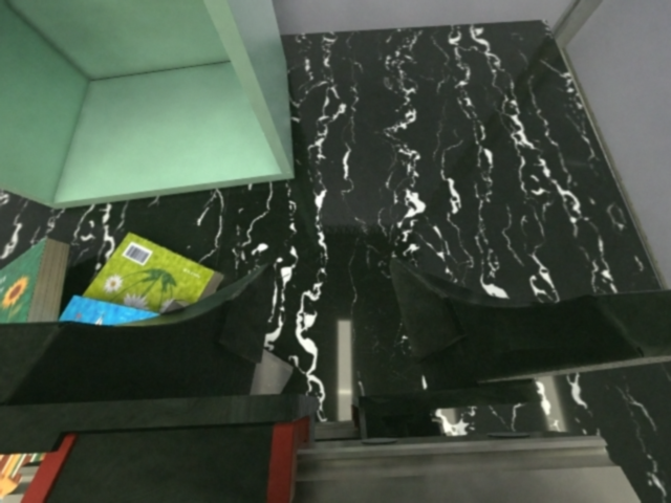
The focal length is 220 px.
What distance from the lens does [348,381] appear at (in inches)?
9.11

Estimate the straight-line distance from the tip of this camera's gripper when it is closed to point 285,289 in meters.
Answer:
0.138

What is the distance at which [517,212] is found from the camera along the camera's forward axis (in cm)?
27.7

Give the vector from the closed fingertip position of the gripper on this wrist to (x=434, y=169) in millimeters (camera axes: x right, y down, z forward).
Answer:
(141, -118, 156)

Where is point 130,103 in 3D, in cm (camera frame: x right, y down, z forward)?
(-32.9, -23.8, 34.7)

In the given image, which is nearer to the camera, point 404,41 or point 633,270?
point 633,270

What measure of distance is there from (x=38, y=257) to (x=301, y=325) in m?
0.305

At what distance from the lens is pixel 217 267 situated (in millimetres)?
276

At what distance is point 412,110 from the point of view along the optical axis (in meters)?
0.334

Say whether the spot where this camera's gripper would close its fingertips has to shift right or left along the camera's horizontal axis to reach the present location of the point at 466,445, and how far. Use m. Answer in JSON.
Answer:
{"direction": "right", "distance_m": 0.020}

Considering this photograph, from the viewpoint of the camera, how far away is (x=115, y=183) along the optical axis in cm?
30.2

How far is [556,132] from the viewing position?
12.18 inches

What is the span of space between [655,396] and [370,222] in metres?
0.333

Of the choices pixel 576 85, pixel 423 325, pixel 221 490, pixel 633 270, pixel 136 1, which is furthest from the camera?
pixel 576 85

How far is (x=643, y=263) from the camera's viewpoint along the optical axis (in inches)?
9.90

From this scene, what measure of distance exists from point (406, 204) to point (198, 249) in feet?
0.920

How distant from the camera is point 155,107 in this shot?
1.121 feet

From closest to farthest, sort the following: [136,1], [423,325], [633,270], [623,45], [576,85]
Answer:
[423,325]
[633,270]
[136,1]
[623,45]
[576,85]

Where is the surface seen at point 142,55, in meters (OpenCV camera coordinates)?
(-0.307, -0.312, 0.344)

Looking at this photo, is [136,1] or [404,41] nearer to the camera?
[136,1]

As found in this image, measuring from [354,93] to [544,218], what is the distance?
0.325 metres

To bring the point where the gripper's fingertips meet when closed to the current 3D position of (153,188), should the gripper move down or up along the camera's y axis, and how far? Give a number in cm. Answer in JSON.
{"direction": "up", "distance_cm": 9.1}

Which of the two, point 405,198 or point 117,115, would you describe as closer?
point 405,198

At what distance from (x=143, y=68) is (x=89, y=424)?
0.549 metres

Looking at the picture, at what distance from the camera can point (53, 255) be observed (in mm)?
253

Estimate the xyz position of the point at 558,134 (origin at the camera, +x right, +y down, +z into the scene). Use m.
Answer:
(0.317, -0.166, 0.308)

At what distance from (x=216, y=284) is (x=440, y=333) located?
0.257 metres
